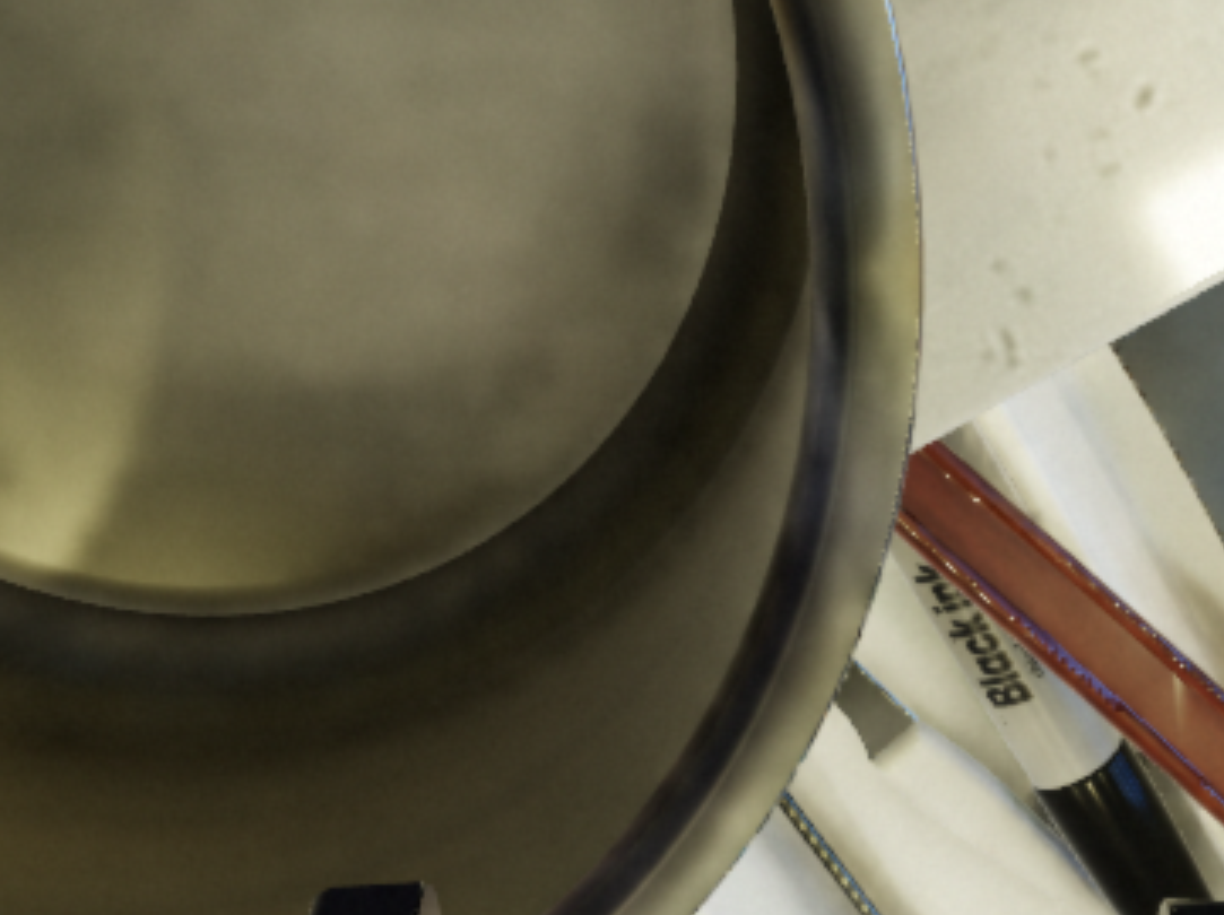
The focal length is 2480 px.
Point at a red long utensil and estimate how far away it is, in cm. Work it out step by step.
Location: (1188, 733)
Edge pixels: (1152, 765), (1222, 688)
Apparent size = sqrt((1222 - 1152)**2 + (765 - 688)**2) = 104 px
Actual size ~ 1.8 cm
Depth = focal length * actual size / apparent size = 2480 * 1.8 / 104 = 42.9 cm
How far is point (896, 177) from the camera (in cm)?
18.2
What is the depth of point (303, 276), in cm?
28.6
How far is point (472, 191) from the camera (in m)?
0.281
